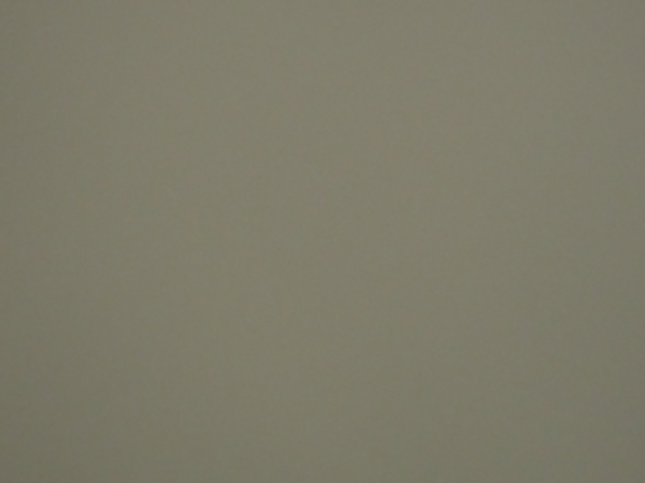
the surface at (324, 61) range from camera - 4.1 feet
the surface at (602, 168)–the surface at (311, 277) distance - 0.5 feet
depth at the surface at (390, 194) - 4.1 feet
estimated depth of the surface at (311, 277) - 4.3 feet
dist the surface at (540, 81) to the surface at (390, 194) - 0.3 feet
